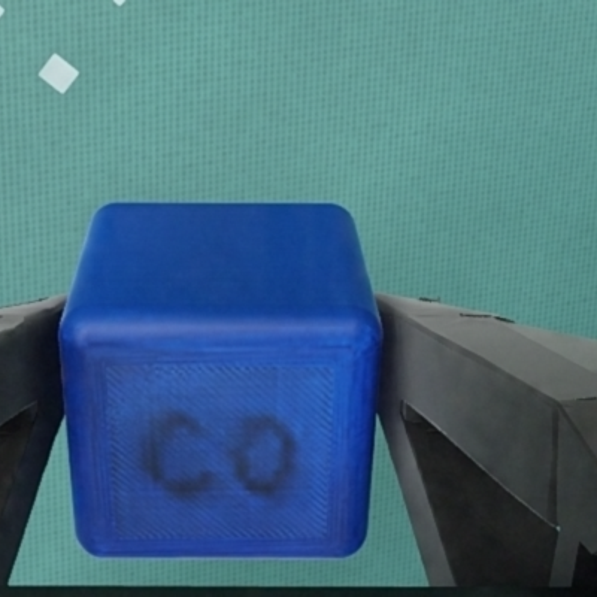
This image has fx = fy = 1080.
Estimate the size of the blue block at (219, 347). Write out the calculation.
Physical span ≈ 5.1 cm
Edge pixels: (218, 558), (221, 203)
Span in the image = sqrt((221 - 218)^2 + (558 - 203)^2) = 355 px
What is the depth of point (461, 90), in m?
0.25
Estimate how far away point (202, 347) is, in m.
0.13
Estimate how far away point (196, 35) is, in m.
0.24
